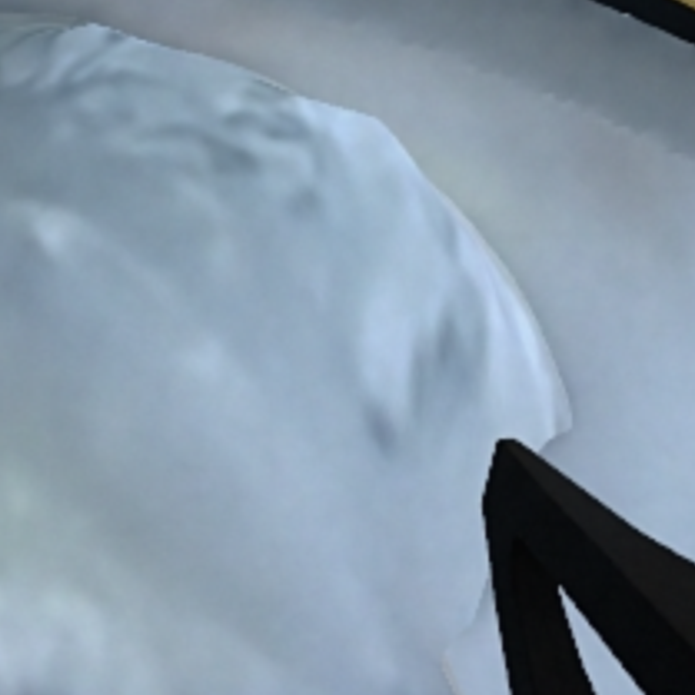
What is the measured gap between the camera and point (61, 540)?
0.209 metres

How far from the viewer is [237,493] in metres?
0.220

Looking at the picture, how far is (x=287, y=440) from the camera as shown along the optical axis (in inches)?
9.11

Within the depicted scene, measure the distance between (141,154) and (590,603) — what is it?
0.173m

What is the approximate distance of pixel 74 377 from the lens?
206mm

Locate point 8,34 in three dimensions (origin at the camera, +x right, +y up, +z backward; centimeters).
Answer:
(-10.9, 10.4, -24.1)

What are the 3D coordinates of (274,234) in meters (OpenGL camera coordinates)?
(-0.020, 0.032, -0.228)

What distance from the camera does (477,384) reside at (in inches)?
11.23

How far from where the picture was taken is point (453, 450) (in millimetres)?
294

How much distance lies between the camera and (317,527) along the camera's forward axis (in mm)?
234

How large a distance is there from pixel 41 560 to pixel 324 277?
11.3 centimetres

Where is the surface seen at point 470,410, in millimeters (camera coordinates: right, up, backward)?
(44, -22, -289)

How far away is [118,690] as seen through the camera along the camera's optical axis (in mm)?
209

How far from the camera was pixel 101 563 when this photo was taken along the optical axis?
20.9cm
